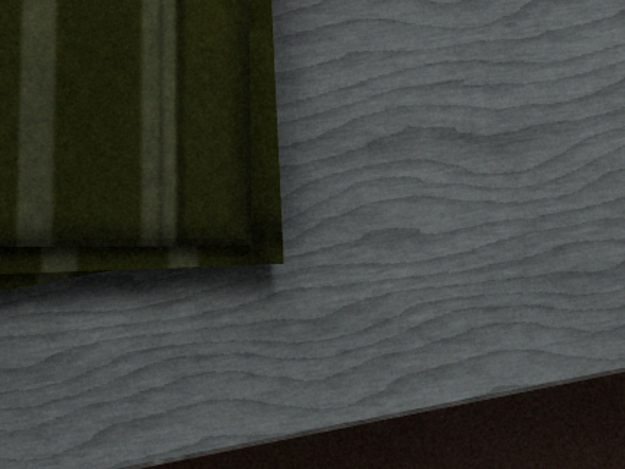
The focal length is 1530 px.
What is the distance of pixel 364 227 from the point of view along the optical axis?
34.2 cm

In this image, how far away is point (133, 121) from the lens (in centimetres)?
32.5

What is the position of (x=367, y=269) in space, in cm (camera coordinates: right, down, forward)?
(1.2, 0.8, 34.0)

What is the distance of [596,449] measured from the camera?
0.440m

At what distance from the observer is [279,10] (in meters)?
0.350

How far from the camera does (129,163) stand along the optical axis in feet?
1.061

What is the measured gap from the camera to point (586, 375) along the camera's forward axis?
340 millimetres

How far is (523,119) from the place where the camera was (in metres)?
0.348

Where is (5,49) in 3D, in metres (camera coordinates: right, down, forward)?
(-0.066, -0.039, 0.325)

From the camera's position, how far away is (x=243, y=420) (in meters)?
0.333

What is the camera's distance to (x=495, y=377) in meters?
0.338

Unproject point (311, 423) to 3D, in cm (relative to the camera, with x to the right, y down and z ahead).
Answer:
(0.0, 4.1, 33.4)
